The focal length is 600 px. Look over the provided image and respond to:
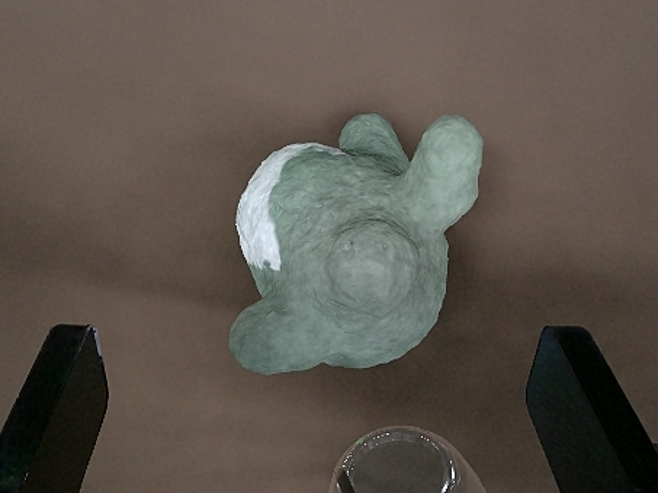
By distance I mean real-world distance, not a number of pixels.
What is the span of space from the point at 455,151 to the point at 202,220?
0.122 m

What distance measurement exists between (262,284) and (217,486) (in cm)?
14.7

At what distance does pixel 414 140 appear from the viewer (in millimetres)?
247

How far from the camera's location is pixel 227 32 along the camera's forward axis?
0.229m

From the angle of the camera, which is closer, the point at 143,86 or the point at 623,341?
the point at 143,86

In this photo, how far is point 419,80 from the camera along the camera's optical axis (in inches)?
9.40

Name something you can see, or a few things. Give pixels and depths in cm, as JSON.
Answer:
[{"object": "green plush toy", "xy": [344, 214], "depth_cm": 18.0}]

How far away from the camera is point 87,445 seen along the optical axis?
10.9cm

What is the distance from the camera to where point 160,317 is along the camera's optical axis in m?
0.268

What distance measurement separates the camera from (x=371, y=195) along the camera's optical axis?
0.606 ft

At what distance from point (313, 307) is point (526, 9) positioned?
0.143 metres

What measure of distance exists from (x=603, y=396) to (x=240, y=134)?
0.584ft

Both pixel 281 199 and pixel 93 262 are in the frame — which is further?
pixel 93 262

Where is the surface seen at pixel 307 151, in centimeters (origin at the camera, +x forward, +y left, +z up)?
(20.1, 0.7, 3.1)

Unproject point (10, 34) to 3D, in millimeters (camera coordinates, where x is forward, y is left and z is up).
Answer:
(225, 122, 81)

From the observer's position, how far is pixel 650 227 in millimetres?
264

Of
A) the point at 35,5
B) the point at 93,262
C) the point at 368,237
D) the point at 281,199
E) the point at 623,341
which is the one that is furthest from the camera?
the point at 623,341

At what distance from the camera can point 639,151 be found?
253 mm
